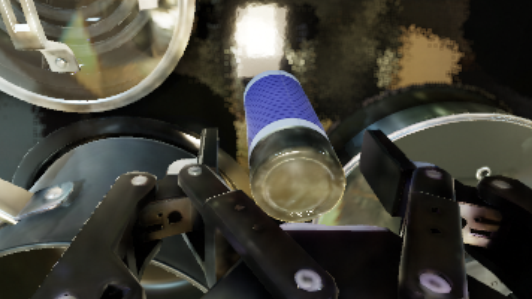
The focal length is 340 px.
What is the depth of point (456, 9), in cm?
22.5
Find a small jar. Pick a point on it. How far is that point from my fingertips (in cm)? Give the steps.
Where the fingertips would meet: pixel (286, 142), depth ≈ 17.0 cm
Small jar: pixel (278, 103), depth ≈ 19.2 cm
Ahead = object depth - fingertip depth = 19.2 - 17.0 = 2.2 cm
Right of the fingertips ≈ 0.0 cm
Down from the fingertips ≈ -2.0 cm
Straight-line distance = sqrt(ahead^2 + right^2 + down^2) = sqrt(2.2^2 + 0.0^2 + (-2.0)^2) = 3.0 cm
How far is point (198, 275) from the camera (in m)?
0.172
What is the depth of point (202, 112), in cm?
26.4
